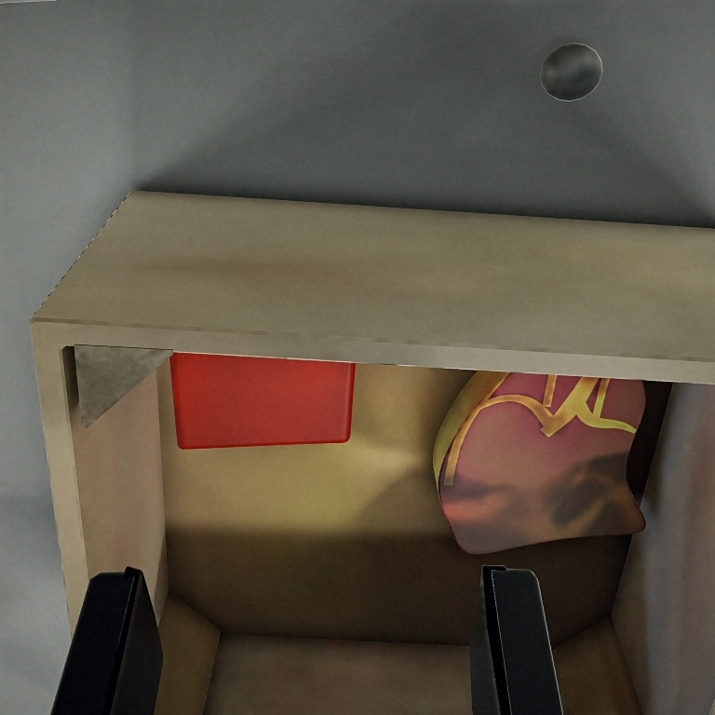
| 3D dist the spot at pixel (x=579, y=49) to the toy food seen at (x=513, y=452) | 9 centimeters |
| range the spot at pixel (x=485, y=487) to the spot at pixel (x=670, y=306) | 7 centimeters |
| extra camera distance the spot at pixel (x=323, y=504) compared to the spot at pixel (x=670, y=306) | 7 centimeters |
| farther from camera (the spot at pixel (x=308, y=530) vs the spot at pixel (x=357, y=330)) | the spot at pixel (x=308, y=530) |
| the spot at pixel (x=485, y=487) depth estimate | 20 centimeters |
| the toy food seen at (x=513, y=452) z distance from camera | 20 centimeters |
